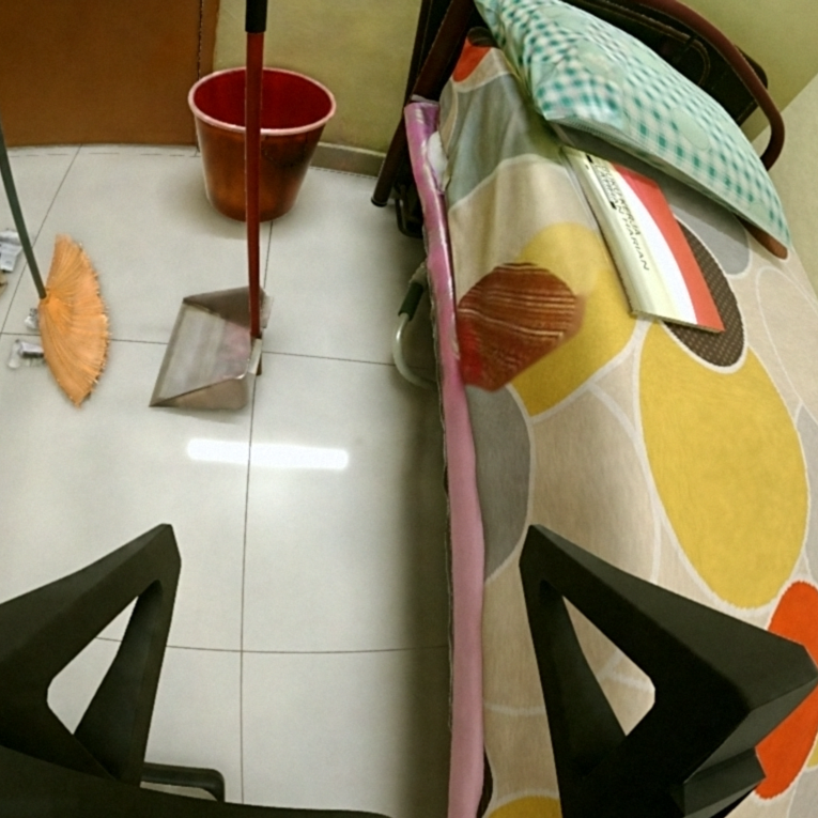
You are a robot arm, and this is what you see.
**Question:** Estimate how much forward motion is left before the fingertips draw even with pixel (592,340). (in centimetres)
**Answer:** 33.5 cm

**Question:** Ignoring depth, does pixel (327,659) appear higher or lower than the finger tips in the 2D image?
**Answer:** lower

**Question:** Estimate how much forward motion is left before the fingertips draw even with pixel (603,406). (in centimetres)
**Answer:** 28.4 cm

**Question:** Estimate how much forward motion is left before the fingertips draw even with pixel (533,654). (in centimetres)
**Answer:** 18.7 cm

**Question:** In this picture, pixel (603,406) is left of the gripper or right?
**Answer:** right

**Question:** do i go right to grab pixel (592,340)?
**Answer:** yep

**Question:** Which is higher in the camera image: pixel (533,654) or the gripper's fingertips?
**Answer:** the gripper's fingertips

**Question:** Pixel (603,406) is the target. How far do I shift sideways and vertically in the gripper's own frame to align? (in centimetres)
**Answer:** 24.4 cm to the right, 9.7 cm down

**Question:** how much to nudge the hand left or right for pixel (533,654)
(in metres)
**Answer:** 0.196 m to the right

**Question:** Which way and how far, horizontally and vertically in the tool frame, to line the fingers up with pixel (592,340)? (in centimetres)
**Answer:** 24.7 cm to the right, 4.8 cm down

